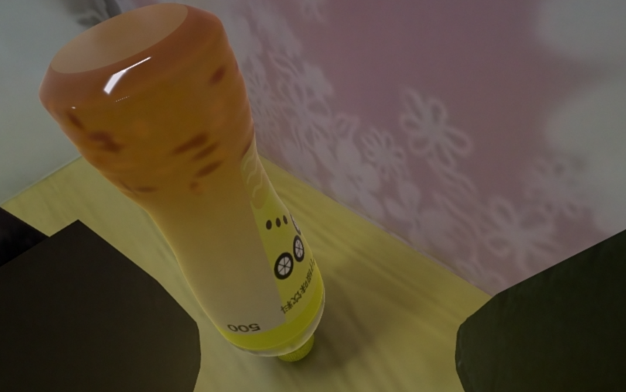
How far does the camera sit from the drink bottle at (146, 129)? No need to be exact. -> 13 centimetres
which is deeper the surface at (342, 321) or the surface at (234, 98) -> the surface at (342, 321)
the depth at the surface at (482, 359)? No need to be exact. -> 8 centimetres
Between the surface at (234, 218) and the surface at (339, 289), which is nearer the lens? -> the surface at (234, 218)
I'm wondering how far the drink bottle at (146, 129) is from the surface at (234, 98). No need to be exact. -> 3 centimetres
